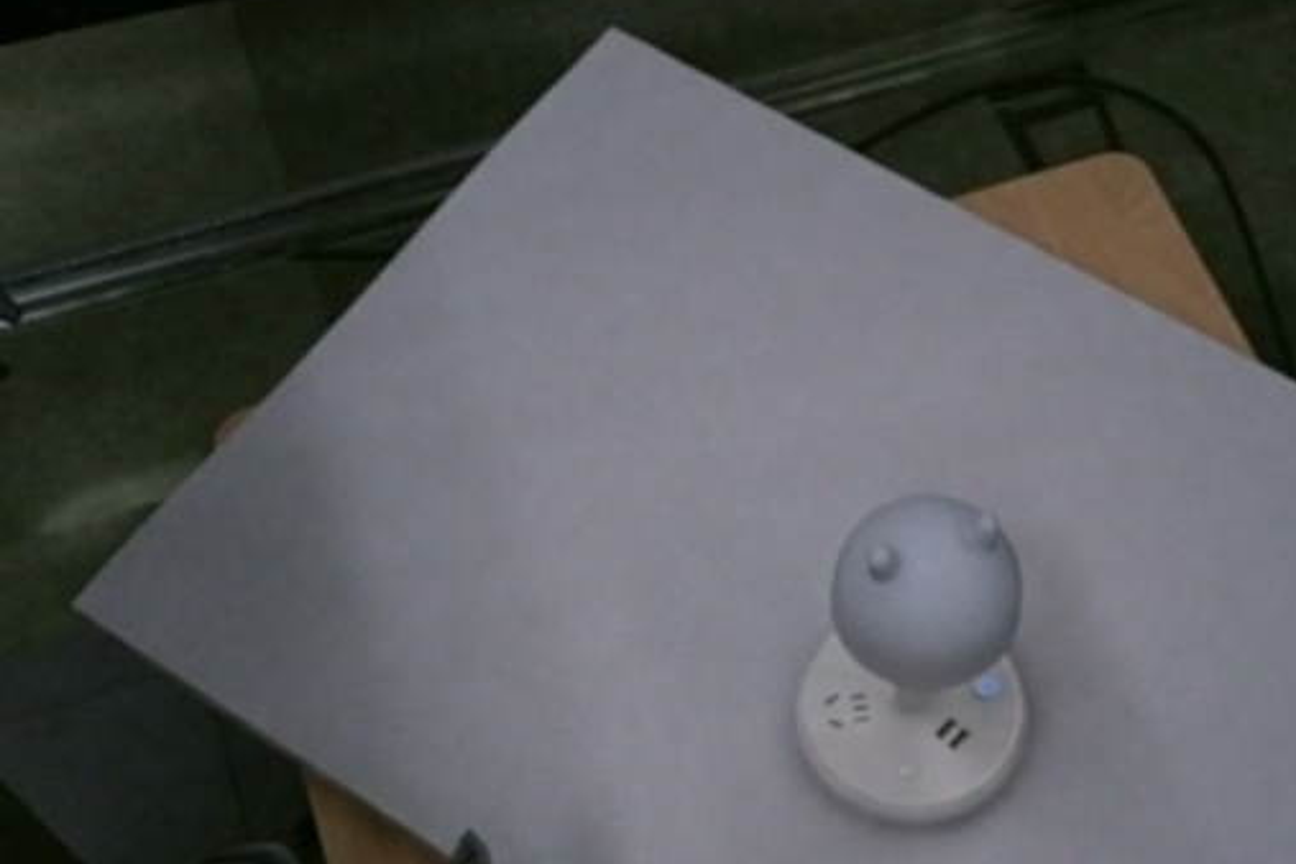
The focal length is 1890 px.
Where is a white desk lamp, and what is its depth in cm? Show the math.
Pixel: (903, 740)
Endpoints: (812, 658), (1009, 658)
Apparent size = 1009 − 812 = 197 px
Physical size ≈ 10.3 cm
Distance from the camera = focal length × physical size / apparent size = 1890 × 10.3 / 197 = 98.8 cm
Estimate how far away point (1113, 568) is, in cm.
104.6
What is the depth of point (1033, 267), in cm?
113.7
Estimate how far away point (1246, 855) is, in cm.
97.3
